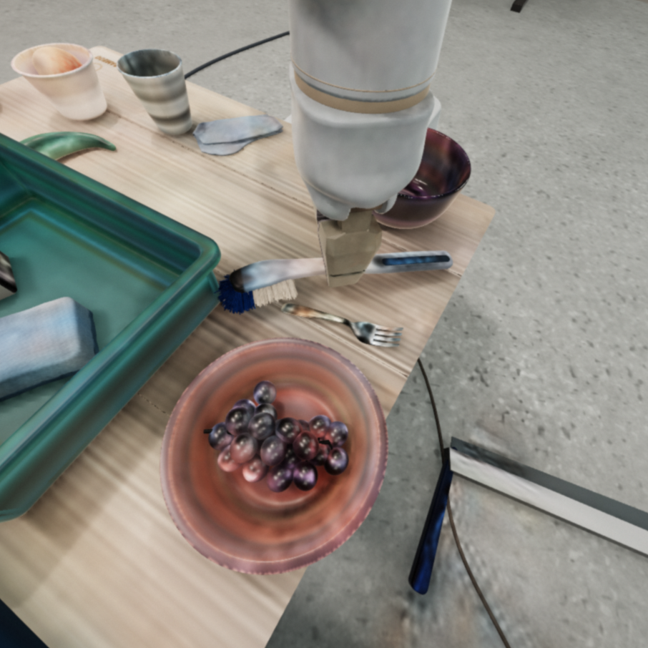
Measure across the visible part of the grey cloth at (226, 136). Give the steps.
Physical size: about 12.9 cm
Opposite edges: (196, 141), (282, 129)
Size in the image = sqrt((282 - 196)^2 + (141 - 129)^2) = 87 px
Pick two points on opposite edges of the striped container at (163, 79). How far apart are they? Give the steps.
Physical size: about 7.0 cm
Opposite edges: (141, 103), (183, 73)
Size in the image = sqrt((183 - 141)^2 + (103 - 73)^2) = 52 px
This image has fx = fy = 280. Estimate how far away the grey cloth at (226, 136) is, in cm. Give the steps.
Distance = focal length * physical size / size in the image = 280 * 12.9 / 87 = 41.5 cm
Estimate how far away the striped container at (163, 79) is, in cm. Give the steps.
Distance = focal length * physical size / size in the image = 280 * 7.0 / 52 = 37.7 cm
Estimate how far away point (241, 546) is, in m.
0.180
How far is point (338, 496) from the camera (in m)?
0.213
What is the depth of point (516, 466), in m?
0.674
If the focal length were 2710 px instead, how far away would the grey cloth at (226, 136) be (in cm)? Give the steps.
Distance = focal length * physical size / size in the image = 2710 * 12.9 / 87 = 401.8 cm
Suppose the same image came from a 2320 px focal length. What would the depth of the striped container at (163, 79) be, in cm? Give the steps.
Distance = focal length * physical size / size in the image = 2320 * 7.0 / 52 = 312.3 cm
